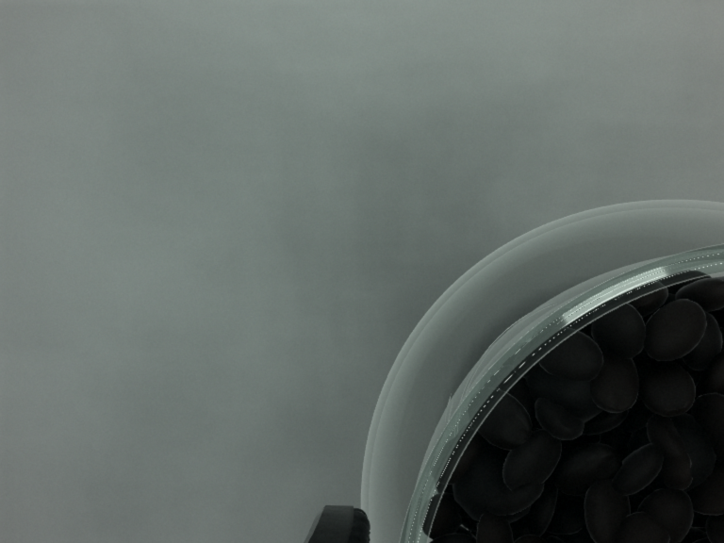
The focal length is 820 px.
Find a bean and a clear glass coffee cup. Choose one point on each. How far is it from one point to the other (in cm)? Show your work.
Bean: pixel (580, 462), depth ≈ 10.9 cm
Clear glass coffee cup: pixel (460, 327), depth ≈ 11.3 cm
Offset in the image plane ≈ 2.3 cm
Depth offset = 11.3 − 10.9 = 0.4 cm
Straight-line distance = √(offset in the image plane² + depth offset²) = √(2.3² + 0.4²) = 2.3 cm
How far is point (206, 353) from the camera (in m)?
0.173
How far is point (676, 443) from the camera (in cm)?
10.7
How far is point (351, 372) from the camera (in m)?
0.173
